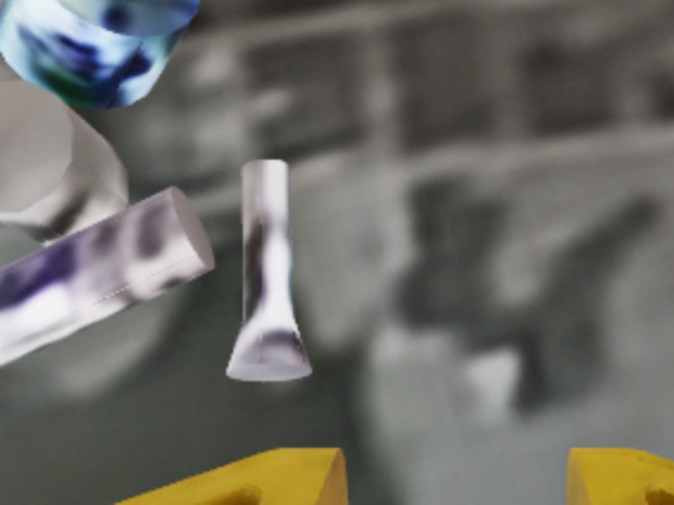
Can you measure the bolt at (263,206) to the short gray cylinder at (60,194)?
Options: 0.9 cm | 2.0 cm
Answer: 2.0 cm
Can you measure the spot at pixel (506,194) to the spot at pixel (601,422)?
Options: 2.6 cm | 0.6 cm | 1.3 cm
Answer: 2.6 cm
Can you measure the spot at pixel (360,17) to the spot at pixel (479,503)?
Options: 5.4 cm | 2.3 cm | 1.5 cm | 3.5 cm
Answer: 5.4 cm
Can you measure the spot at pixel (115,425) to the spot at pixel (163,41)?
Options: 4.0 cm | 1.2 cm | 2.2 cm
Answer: 4.0 cm
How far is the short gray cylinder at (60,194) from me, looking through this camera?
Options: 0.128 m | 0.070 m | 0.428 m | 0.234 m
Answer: 0.128 m
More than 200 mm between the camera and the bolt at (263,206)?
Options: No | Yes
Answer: No
